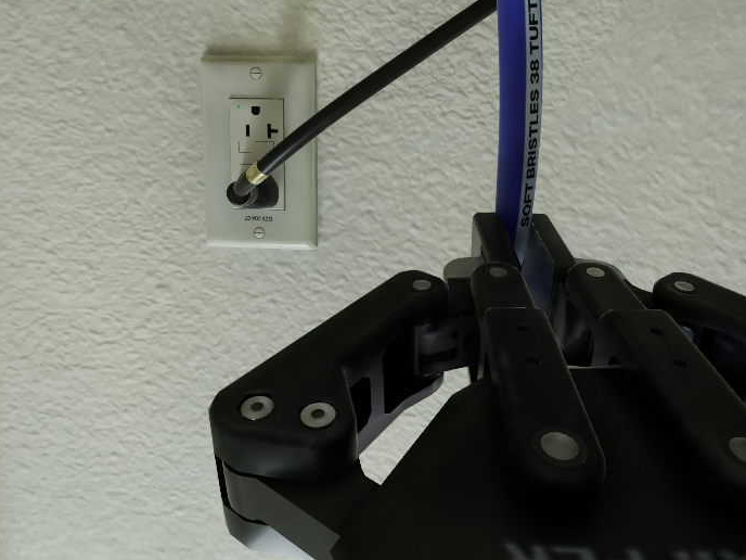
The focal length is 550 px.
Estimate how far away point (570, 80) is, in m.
0.32
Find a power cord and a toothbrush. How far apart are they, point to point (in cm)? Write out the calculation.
Power cord: pixel (297, 137), depth: about 25.0 cm
Toothbrush: pixel (517, 162), depth: about 14.8 cm
Gap across the image: about 8.3 cm
Depth gap = 25.0 - 14.8 = 10.2 cm
Distance = sqrt(gap across the image^2 + depth gap^2) = sqrt(8.3^2 + 10.2^2) = 13.2 cm
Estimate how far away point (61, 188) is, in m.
0.35
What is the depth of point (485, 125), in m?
0.33
